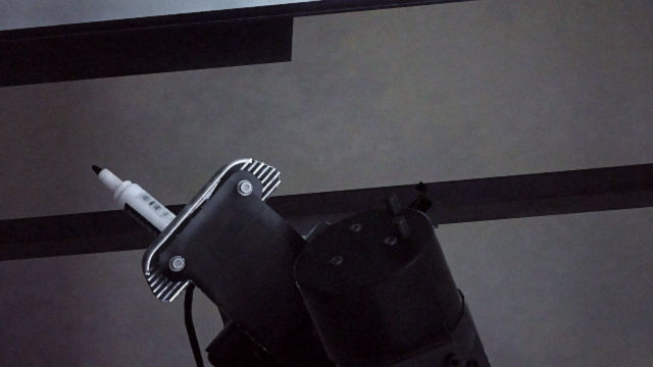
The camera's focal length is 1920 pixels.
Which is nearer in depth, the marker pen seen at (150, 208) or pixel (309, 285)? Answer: pixel (309, 285)
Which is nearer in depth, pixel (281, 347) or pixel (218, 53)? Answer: pixel (281, 347)
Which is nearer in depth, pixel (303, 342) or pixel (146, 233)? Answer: pixel (303, 342)
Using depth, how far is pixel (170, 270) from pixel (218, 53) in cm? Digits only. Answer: 31.9
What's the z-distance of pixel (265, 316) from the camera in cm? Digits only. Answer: 86.8
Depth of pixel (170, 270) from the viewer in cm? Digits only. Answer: 85.4
